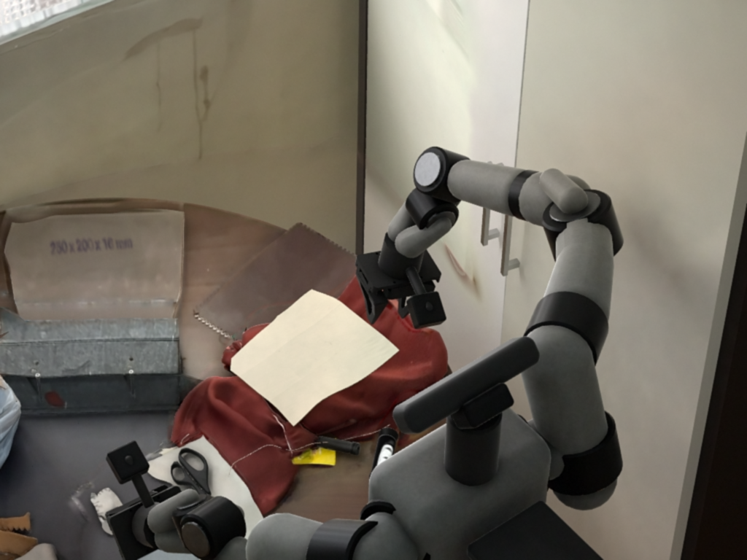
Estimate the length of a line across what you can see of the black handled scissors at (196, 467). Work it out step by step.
Actual span ≈ 4.7 cm
Endpoints: (188, 485), (202, 455)
Span in pixels = √((202 - 188)² + (485 - 455)²) = 33 px
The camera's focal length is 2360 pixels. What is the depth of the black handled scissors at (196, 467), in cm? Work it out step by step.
Depth = focal length × actual span / span in pixels = 2360 × 4.7 / 33 = 336.1 cm
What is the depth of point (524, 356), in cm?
254.5
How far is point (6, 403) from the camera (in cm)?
317.7
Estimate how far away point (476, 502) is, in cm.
259.7
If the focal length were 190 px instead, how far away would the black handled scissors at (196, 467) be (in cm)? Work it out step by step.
Depth = focal length × actual span / span in pixels = 190 × 4.7 / 33 = 27.1 cm
